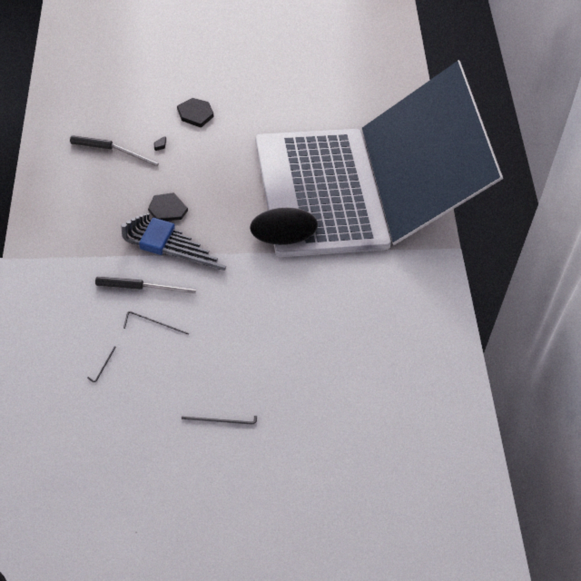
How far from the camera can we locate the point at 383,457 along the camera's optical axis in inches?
50.42

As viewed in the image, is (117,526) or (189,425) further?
(189,425)

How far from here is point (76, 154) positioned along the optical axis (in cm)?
156.3

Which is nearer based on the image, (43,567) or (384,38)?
(43,567)

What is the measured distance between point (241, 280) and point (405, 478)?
0.382 meters

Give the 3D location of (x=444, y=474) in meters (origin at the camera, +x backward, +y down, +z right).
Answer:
(-1.271, 0.241, 0.201)

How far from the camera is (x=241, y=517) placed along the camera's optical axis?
1.223 metres

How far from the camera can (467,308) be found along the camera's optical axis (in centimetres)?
142.7

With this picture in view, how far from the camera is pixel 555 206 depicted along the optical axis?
59.13 inches

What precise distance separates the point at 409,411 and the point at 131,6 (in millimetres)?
940

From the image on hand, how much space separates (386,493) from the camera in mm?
1252

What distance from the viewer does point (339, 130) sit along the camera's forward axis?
1.604 metres

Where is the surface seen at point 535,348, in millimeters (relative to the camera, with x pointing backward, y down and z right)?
(-1610, 96, 405)

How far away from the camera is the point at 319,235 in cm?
147.2

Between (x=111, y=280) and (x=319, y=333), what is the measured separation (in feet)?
1.019

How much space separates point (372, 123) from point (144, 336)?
0.528 meters

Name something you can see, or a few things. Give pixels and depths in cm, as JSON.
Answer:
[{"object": "dark hexagonal plate", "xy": [201, 113], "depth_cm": 161.8}, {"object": "black hexagonal plate", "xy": [166, 211], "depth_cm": 149.5}, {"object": "laptop", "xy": [448, 144], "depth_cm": 146.3}, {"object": "screwdriver", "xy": [117, 283], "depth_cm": 140.6}, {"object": "black mouse", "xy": [268, 231], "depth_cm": 144.3}]

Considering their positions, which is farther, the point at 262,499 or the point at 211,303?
the point at 211,303
